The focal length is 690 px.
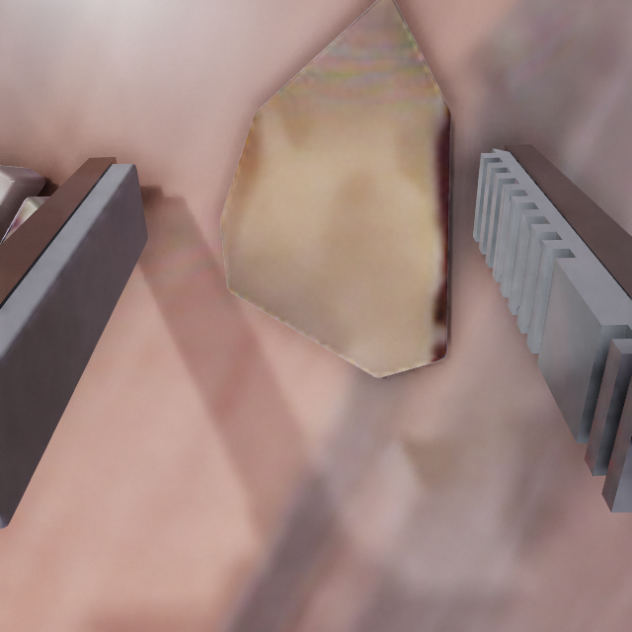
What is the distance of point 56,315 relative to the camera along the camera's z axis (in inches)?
2.50

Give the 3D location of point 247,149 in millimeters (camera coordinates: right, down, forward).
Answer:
(-10, -24, 100)

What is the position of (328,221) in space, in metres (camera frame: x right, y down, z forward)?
(0.002, -0.014, 0.102)

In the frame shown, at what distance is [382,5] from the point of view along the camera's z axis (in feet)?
0.317

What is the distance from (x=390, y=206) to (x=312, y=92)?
0.78 inches

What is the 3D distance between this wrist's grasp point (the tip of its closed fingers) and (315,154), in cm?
0.8

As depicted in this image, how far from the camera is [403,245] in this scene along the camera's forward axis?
0.103 meters

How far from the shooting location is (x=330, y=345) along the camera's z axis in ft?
0.346

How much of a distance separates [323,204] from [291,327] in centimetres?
1.9

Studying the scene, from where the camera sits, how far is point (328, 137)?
0.100m

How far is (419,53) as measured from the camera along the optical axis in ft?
0.321

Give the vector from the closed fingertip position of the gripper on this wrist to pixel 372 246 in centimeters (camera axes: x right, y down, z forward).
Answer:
(0.9, 0.6, 0.7)

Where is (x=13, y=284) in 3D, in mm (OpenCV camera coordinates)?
(-27, -3, 62)

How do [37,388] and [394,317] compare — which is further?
[394,317]

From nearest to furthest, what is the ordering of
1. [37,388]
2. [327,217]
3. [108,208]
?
[37,388], [108,208], [327,217]

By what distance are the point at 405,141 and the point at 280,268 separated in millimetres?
26

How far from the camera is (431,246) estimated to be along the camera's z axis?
0.103 metres

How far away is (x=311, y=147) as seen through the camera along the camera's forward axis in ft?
0.329

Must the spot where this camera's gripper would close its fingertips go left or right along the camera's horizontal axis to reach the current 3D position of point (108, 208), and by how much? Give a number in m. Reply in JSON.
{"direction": "left", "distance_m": 0.024}

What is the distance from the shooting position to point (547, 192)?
0.256ft

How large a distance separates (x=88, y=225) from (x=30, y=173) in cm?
3.2

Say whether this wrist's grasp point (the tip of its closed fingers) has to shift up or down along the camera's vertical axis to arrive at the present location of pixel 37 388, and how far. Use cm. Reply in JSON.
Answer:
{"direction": "down", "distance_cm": 2.3}

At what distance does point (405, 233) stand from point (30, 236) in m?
0.053

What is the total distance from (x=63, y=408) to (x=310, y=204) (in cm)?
5.0

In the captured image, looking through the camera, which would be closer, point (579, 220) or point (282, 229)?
point (579, 220)

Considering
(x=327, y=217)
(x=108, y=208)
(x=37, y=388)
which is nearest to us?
(x=37, y=388)

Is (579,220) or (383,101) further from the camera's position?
(383,101)
